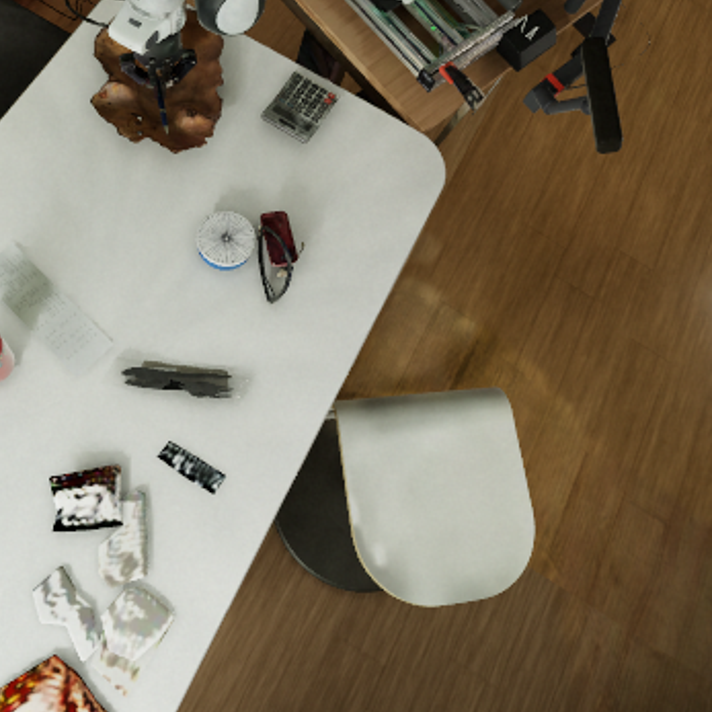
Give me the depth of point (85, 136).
Approximately 1.32 metres.

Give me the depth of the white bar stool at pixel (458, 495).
Approximately 1.50 metres.

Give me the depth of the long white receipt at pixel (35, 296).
Approximately 1.22 metres.

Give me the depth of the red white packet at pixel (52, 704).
Approximately 1.07 metres.

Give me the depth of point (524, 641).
Approximately 2.03 metres.

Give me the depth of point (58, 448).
Approximately 1.17 metres.

